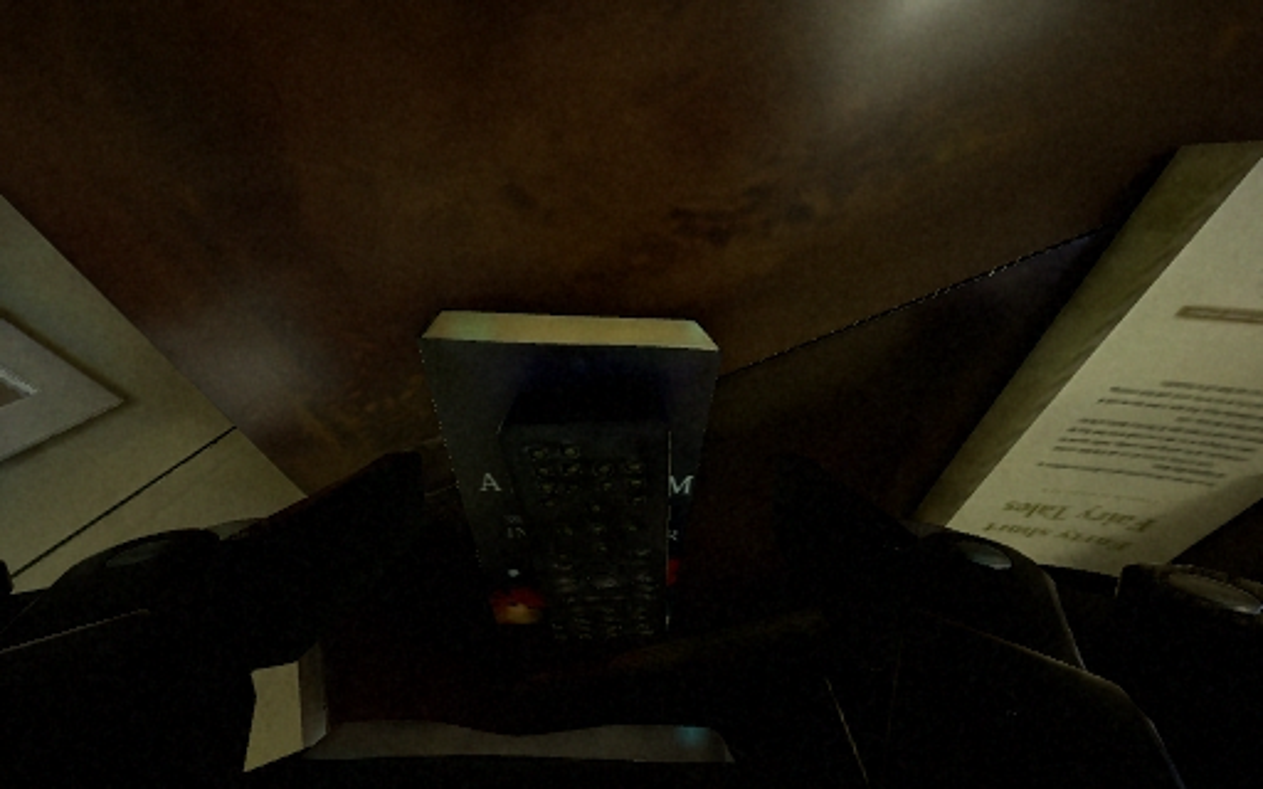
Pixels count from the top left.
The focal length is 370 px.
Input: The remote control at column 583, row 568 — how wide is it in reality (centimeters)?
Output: 5.6 cm
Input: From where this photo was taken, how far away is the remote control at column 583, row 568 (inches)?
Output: 6.2 in
